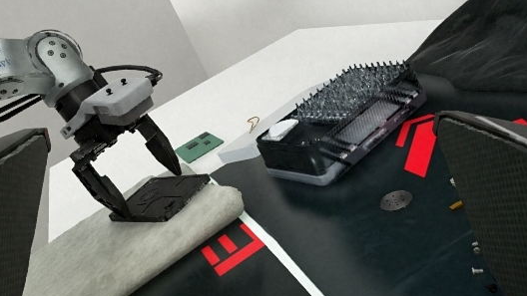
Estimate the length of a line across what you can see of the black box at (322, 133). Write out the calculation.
True size ≈ 16.9 cm
Edge pixels: (268, 172), (413, 68)
Size in the image = √((413 − 268)² + (172 − 68)²) = 178 px
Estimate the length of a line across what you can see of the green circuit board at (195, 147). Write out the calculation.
True size ≈ 5.3 cm
Edge pixels: (180, 157), (215, 136)
Size in the image = √((215 − 180)² + (157 − 136)²) = 41 px
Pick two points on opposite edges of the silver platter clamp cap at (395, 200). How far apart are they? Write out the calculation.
True size ≈ 2.4 cm
Edge pixels: (380, 208), (410, 193)
Size in the image = √((410 − 380)² + (208 − 193)²) = 34 px
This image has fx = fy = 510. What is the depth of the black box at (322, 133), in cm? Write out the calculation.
Distance = focal length × true size ÷ size in the image = 510 × 16.9 ÷ 178 = 48.4 cm
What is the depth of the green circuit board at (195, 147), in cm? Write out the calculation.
Distance = focal length × true size ÷ size in the image = 510 × 5.3 ÷ 41 = 65.9 cm
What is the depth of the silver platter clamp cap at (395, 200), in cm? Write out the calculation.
Distance = focal length × true size ÷ size in the image = 510 × 2.4 ÷ 34 = 36.0 cm
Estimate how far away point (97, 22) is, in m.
1.90
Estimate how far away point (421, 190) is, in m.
0.36
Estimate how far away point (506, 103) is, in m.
0.42
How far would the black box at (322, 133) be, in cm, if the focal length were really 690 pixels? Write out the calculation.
Distance = focal length × true size ÷ size in the image = 690 × 16.9 ÷ 178 = 65.5 cm
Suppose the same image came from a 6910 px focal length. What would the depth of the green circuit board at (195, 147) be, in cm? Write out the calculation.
Distance = focal length × true size ÷ size in the image = 6910 × 5.3 ÷ 41 = 893.2 cm
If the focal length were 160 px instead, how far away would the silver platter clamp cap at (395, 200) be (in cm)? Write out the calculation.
Distance = focal length × true size ÷ size in the image = 160 × 2.4 ÷ 34 = 11.3 cm
